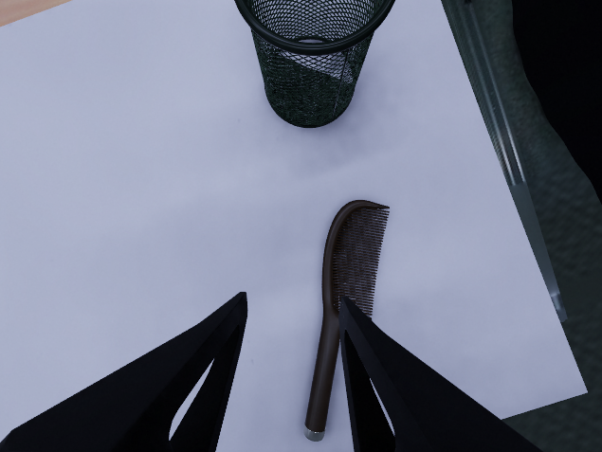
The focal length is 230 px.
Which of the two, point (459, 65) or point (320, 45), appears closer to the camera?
point (320, 45)

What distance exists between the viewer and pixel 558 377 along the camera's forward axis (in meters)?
0.207

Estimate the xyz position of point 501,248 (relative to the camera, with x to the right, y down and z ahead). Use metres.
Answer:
(0.183, 0.021, 0.211)

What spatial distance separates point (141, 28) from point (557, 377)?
1.636 feet

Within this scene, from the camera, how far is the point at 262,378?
215 millimetres

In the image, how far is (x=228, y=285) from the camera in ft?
0.711

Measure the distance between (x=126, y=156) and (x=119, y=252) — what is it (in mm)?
91

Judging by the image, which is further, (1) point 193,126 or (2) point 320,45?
(1) point 193,126

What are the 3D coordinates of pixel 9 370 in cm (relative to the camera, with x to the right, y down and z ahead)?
(-27.7, 13.7, 22.0)

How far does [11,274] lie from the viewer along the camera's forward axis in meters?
0.221

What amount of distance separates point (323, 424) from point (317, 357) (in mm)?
55

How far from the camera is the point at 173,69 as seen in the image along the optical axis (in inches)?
8.63

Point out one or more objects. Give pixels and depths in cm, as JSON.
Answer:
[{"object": "brown comb", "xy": [320, 370], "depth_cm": 20.1}, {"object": "black mesh cup", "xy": [363, 37], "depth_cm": 12.0}]

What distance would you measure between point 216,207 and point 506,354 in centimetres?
29.7

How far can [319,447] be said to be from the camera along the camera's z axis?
212 millimetres

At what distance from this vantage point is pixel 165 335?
0.218 meters

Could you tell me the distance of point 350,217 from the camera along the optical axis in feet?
0.705
